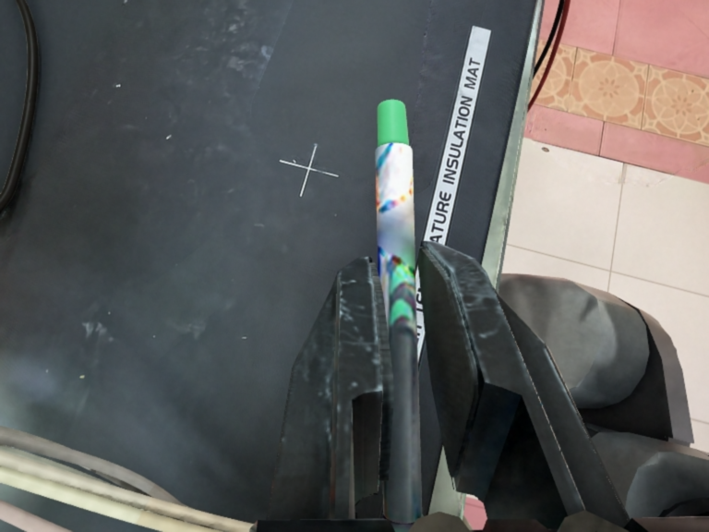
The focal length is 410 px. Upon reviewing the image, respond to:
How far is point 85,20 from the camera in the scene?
17.8 centimetres

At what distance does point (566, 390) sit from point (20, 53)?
0.769 feet

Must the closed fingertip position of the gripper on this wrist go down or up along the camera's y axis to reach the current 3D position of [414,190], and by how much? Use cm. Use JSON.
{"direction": "up", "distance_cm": 3.0}

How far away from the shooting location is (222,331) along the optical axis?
0.518ft

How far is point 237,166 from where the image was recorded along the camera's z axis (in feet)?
0.558

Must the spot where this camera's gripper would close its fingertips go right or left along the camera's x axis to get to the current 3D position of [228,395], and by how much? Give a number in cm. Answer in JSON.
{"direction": "left", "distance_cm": 5.8}

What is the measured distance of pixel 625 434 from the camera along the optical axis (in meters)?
0.244

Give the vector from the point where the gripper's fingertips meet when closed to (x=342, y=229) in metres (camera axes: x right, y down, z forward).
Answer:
(-0.015, -0.013, 0.062)

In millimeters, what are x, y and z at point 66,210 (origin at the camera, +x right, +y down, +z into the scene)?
(-115, -22, 163)

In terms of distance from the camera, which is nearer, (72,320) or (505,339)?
(505,339)

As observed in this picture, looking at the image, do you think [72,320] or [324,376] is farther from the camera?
[72,320]

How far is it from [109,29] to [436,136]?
0.492ft

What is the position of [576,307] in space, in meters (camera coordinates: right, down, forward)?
(0.152, 0.028, 0.279)

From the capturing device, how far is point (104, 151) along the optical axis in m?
0.168

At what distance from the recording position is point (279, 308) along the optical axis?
0.526 ft

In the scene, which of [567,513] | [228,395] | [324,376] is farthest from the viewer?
[228,395]

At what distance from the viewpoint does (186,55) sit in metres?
0.178

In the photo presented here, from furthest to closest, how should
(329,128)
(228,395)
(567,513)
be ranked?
(329,128) > (228,395) > (567,513)

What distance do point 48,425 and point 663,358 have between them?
1.097ft

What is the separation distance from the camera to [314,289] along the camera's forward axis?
0.533 ft

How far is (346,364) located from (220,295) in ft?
0.374

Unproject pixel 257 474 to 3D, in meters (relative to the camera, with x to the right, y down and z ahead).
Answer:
(-0.036, 0.076, 0.149)

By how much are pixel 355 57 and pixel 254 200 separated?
79 millimetres

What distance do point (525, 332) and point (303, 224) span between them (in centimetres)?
11.3

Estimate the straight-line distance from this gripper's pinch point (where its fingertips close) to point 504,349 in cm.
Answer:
5.0

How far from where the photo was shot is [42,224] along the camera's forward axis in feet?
0.530

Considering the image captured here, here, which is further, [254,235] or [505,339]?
[254,235]
